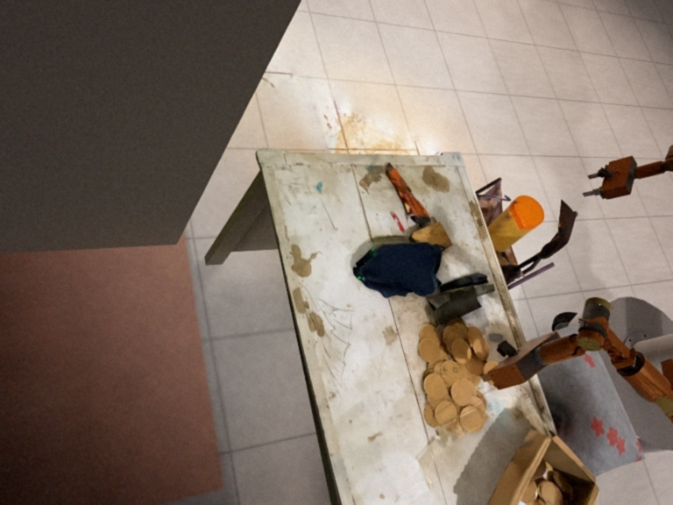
Operator: I'd like the distance from the camera to the chair at (564, 229).
Robot: Roughly 1.77 m.
Operator: I'd like the distance from the camera to the wooden block at (442, 239).
Robot: Roughly 1.49 m.
Operator: I'd like the distance from the camera to the open cardboard box at (567, 466).
Robot: Roughly 1.33 m.
Operator: I'd like the distance from the camera to the tan disc at (430, 386).
Robot: Roughly 1.32 m.
Operator: I'd like the distance from the camera to the spot at (464, 472).
Robot: Roughly 1.29 m.
Operator: I'd like the distance from the camera to the navy blue cloth at (414, 263).
Robot: Roughly 1.41 m.
Operator: Please give distance of the chair at (564, 229) from the navy blue cloth at (414, 263).
Robot: Roughly 0.62 m.
